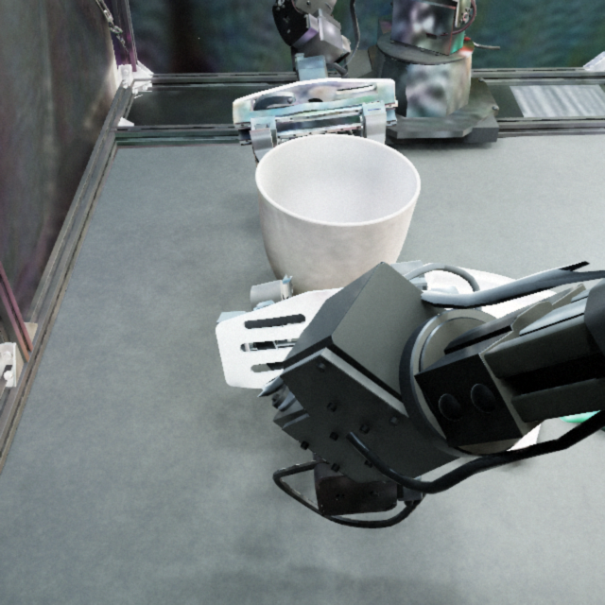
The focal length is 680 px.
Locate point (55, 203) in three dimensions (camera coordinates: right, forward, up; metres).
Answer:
(-0.291, 0.802, 0.116)

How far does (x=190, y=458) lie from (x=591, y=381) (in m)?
0.437

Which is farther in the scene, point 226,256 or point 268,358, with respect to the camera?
point 226,256

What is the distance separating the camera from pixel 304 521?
49.9 cm

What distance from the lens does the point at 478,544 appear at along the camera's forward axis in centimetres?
48.4

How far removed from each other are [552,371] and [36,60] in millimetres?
700

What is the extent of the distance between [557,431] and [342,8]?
2.634 ft

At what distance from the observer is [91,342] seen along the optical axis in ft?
2.101

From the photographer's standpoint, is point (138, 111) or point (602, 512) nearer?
point (602, 512)

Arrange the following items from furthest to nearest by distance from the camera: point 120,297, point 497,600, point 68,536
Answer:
point 120,297 → point 68,536 → point 497,600

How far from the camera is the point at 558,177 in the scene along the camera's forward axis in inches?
33.65

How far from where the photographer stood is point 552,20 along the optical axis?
3.564 feet

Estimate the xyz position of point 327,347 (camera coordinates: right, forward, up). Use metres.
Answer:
(0.008, 0.206, -0.014)

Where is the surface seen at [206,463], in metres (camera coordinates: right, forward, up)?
(-0.076, 0.537, -0.127)

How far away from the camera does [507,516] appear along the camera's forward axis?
1.642ft

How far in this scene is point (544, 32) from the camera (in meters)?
1.103

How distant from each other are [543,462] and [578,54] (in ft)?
2.685

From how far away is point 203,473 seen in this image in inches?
20.90

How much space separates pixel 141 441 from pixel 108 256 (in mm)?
260

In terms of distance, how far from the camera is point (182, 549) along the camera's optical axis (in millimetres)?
483

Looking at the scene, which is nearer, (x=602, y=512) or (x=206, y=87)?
(x=602, y=512)

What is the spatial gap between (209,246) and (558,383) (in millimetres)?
619

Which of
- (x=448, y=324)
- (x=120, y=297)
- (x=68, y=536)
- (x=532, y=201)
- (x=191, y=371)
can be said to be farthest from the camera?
(x=532, y=201)
